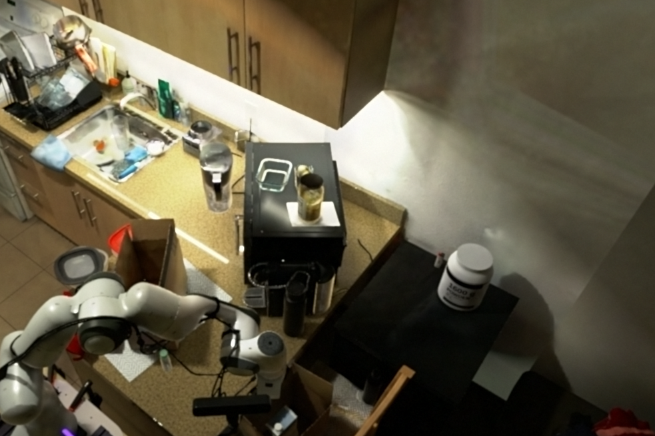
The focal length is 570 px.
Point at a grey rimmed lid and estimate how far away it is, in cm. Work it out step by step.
Position in the image: (76, 261)
Endpoints: (54, 274), (102, 258)
Apparent size = sqrt((102 - 54)^2 + (274 - 258)^2) = 51 px
True size ≈ 18.2 cm
Depth = focal length * true size / apparent size = 570 * 18.2 / 51 = 203.4 cm
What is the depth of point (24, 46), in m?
2.587
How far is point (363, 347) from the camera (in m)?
2.033
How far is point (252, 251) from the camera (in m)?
2.024
